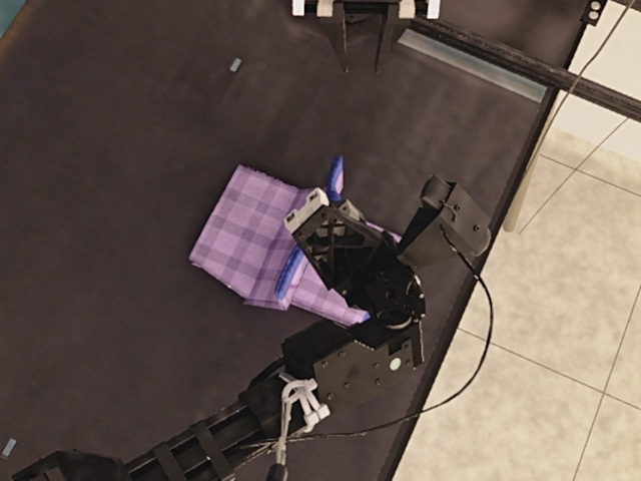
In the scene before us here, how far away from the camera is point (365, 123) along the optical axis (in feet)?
3.58

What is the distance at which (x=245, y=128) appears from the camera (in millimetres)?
1088

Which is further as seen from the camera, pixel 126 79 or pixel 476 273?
pixel 126 79

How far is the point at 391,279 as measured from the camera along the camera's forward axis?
0.71m

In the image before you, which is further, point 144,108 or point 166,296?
point 144,108

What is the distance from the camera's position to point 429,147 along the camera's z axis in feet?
3.55

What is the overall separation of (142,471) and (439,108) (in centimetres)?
67.4

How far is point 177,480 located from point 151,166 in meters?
0.56

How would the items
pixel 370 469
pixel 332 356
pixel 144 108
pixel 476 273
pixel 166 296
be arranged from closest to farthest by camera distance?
pixel 332 356 < pixel 476 273 < pixel 370 469 < pixel 166 296 < pixel 144 108

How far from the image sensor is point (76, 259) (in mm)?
1027

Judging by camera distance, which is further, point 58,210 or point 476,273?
point 58,210

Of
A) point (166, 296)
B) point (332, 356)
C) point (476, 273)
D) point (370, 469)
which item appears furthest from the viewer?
point (166, 296)

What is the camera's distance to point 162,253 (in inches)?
40.60

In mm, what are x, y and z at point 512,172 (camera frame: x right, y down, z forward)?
(246, -87, 1073)

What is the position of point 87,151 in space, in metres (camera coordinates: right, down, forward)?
(-0.300, -0.114, 1.074)

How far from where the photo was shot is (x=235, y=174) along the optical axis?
3.444ft

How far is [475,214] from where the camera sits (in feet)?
2.39

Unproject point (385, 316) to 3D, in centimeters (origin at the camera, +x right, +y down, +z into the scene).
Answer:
(5.2, 6.1, 67.0)

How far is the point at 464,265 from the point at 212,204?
323 mm

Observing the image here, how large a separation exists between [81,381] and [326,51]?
53.0 cm

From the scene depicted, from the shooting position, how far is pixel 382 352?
65.1 cm

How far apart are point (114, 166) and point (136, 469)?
560mm

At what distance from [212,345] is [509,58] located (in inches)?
21.14
